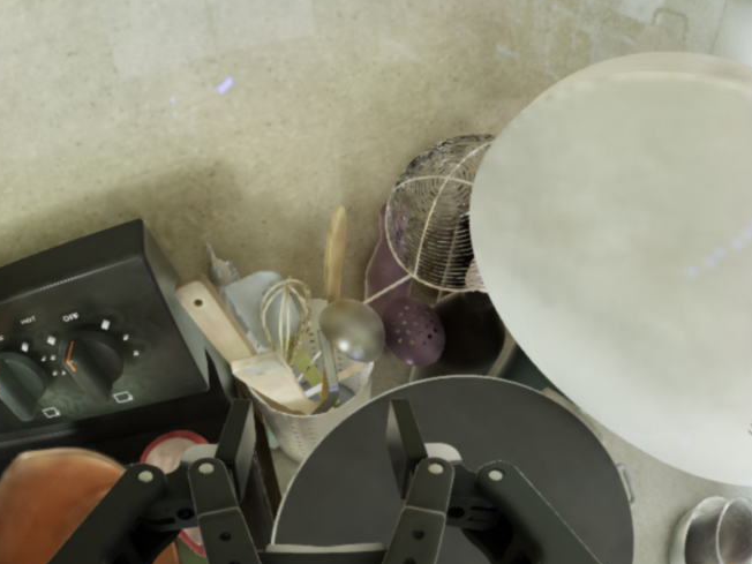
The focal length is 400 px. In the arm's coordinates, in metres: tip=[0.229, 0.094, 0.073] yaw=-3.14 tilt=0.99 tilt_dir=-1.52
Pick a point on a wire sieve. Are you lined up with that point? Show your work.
Wire sieve: at (390, 210)
Where the gripper would land if it went straight down: (331, 474)
Gap right in the image ≈ 0.056 m
Gap up in the image ≈ 0.208 m
Image right, in the arm's axes = (cos(yaw), sin(yaw)) = (cos(-3.14), sin(-3.14)) = (-1.000, -0.002)
Image up, in the arm's axes = (-sin(yaw), cos(yaw)) = (0.002, -1.000)
Move = gap right · image right + gap up · image up = 0.056 · (-1.000, -0.002) + 0.208 · (0.002, -1.000) = (-0.056, -0.208) m
Target = tip + move = (0.229, 0.094) + (-0.056, -0.208) = (0.173, -0.114) m
Distance to move = √((-0.056)² + (-0.208)²) = 0.215 m
Lined up (within 0.02 m)? 0.215 ≥ 0.02, so no
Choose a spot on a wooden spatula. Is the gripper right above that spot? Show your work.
Wooden spatula: at (278, 381)
Where the gripper would land if it went straight down: (331, 474)
Gap right in the image ≈ -0.031 m
Gap up in the image ≈ 0.050 m
Image right, in the arm's axes = (cos(yaw), sin(yaw)) = (cos(-3.14), sin(-3.14)) = (-1.000, -0.002)
Image up, in the arm's axes = (-sin(yaw), cos(yaw)) = (0.002, -1.000)
Move = gap right · image right + gap up · image up = -0.031 · (-1.000, -0.002) + 0.050 · (0.002, -1.000) = (0.031, -0.050) m
Target = tip + move = (0.229, 0.094) + (0.031, -0.050) = (0.260, 0.044) m
Distance to move = √(0.031² + (-0.050)²) = 0.059 m
Lined up (within 0.02 m)? 0.059 ≥ 0.02, so no
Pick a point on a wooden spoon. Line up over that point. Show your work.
Wooden spoon: at (336, 234)
Where the gripper would land if it went straight down: (331, 474)
Gap right in the image ≈ 0.008 m
Gap up in the image ≈ 0.173 m
Image right, in the arm's axes = (cos(yaw), sin(yaw)) = (cos(-3.14), sin(-3.14)) = (-1.000, -0.002)
Image up, in the arm's axes = (-sin(yaw), cos(yaw)) = (0.002, -1.000)
Move = gap right · image right + gap up · image up = 0.008 · (-1.000, -0.002) + 0.173 · (0.002, -1.000) = (-0.008, -0.173) m
Target = tip + move = (0.229, 0.094) + (-0.008, -0.173) = (0.221, -0.079) m
Distance to move = √((-0.008)² + (-0.173)²) = 0.173 m
Lined up to begin with (within 0.02 m)? 0.173 ≥ 0.02, so no
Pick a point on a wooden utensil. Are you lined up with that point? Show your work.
Wooden utensil: at (194, 302)
Where the gripper would land if it went straight down: (331, 474)
Gap right in the image ≈ -0.094 m
Gap up in the image ≈ 0.106 m
Image right, in the arm's axes = (cos(yaw), sin(yaw)) = (cos(-3.14), sin(-3.14)) = (-1.000, -0.002)
Image up, in the arm's axes = (-sin(yaw), cos(yaw)) = (0.002, -1.000)
Move = gap right · image right + gap up · image up = -0.094 · (-1.000, -0.002) + 0.106 · (0.002, -1.000) = (0.094, -0.106) m
Target = tip + move = (0.229, 0.094) + (0.094, -0.106) = (0.323, -0.012) m
Distance to move = √(0.094² + (-0.106)²) = 0.142 m
Lined up (within 0.02 m)? 0.142 ≥ 0.02, so no
